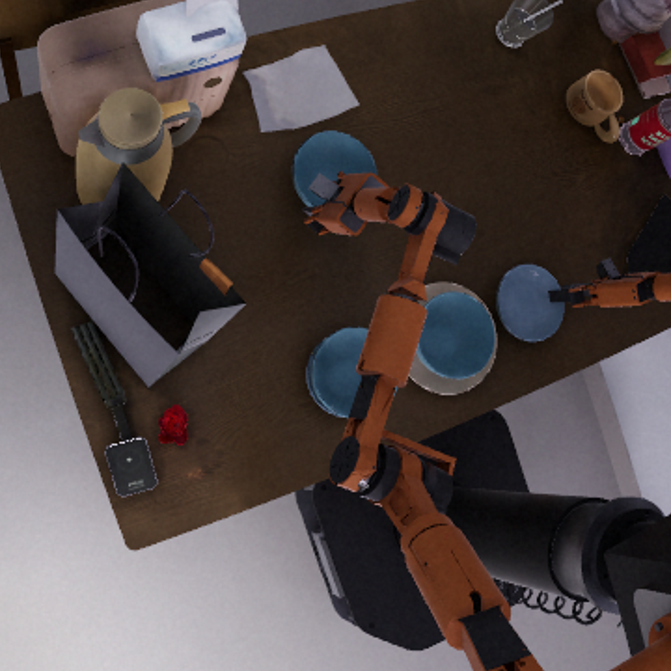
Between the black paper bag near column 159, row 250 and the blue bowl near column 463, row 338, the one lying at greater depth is the blue bowl.
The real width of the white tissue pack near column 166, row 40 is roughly 0.139 meters.
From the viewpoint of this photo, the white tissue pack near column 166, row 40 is 1.089 meters away.
